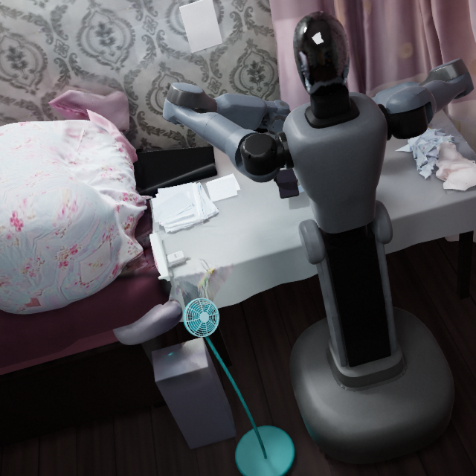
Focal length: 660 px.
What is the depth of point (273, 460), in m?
2.441
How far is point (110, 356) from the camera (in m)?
2.398
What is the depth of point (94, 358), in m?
2.389
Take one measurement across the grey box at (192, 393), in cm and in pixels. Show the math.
Physical size: about 21.9 cm
Opposite edges: (167, 404), (220, 383)
Apparent size = sqrt((220 - 167)^2 + (404 - 383)^2) = 57 px
